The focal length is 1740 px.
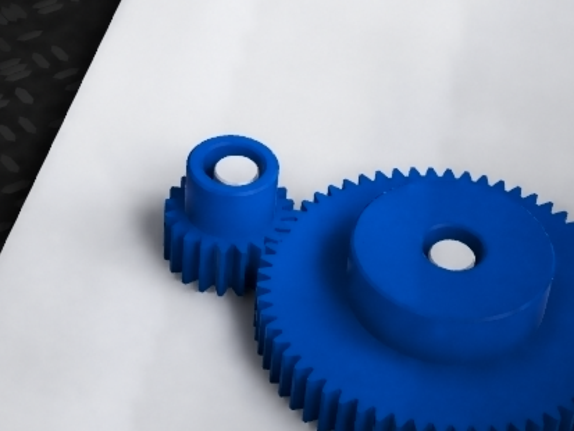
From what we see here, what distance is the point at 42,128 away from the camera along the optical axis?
0.34 m

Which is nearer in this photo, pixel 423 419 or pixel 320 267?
pixel 423 419

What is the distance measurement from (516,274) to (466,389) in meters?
0.02

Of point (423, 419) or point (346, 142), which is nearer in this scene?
point (423, 419)

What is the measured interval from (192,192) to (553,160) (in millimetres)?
78

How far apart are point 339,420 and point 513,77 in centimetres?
10.4

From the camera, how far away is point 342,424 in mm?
272

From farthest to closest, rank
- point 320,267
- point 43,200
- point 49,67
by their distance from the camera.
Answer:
point 49,67, point 43,200, point 320,267

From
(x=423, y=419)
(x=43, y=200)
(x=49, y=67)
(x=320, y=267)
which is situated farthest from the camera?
(x=49, y=67)

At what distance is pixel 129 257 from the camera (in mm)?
302

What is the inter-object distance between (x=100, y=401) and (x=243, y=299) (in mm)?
33

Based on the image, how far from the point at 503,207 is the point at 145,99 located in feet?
0.27

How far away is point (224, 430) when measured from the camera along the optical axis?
0.903ft

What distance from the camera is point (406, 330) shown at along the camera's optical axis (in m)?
0.27

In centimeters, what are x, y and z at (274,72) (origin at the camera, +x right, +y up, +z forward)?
(-0.2, 2.8, 34.3)

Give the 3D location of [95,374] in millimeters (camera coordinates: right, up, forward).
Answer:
(-31, -26, 282)

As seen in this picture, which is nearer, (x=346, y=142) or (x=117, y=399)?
(x=117, y=399)

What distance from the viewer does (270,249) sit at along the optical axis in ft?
0.96

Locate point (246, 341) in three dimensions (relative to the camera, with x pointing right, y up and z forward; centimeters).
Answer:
(-0.7, -2.1, 29.0)

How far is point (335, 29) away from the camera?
1.165ft

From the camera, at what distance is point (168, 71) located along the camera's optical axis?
0.34m

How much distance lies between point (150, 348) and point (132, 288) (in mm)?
14

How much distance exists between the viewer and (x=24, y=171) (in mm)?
327
